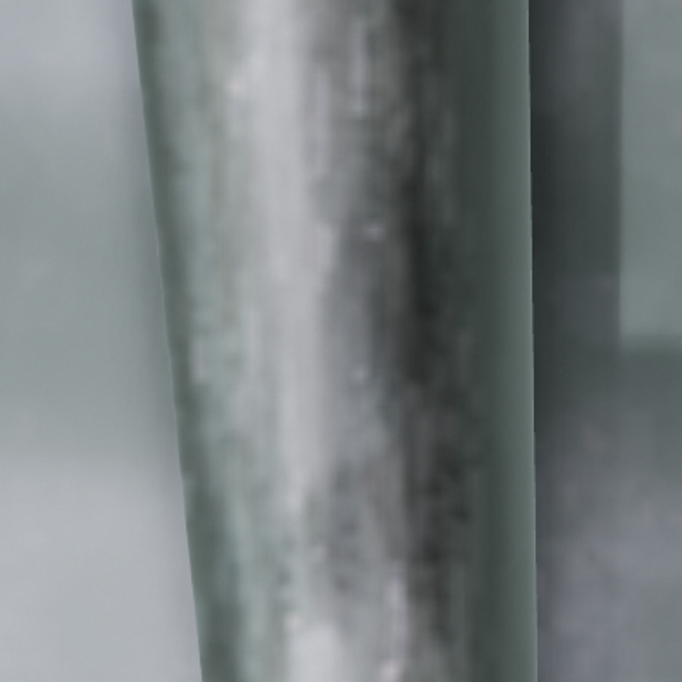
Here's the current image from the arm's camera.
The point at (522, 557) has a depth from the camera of 136 mm.
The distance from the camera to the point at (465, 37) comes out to 115 mm.
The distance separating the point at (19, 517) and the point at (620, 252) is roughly 89 mm.
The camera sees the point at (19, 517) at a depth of 176 mm.
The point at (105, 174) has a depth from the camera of 160 mm.
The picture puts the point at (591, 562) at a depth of 165 mm.
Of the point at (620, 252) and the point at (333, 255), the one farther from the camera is the point at (620, 252).
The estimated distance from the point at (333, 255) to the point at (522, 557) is 42 mm.
